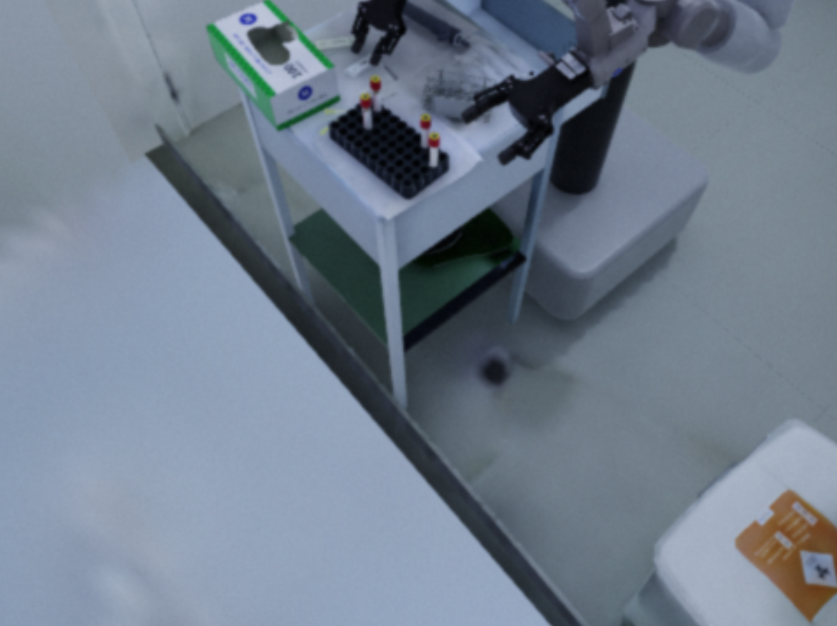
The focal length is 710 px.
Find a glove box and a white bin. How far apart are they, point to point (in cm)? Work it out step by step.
Glove box: pixel (278, 81), depth ≈ 107.8 cm
White bin: pixel (797, 609), depth ≈ 105.1 cm
Gap in the image plane ≈ 111.0 cm
Depth gap = 107.8 - 105.1 = 2.7 cm
Distance = √(gap in the image plane² + depth gap²) = √(111.0² + 2.7²) = 111.0 cm
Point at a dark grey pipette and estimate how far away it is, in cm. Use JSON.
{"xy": [453, 34], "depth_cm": 120.6}
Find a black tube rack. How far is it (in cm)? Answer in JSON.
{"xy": [404, 165], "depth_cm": 105.7}
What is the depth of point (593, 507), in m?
1.605
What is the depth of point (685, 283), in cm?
191.9
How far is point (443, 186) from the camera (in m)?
1.069
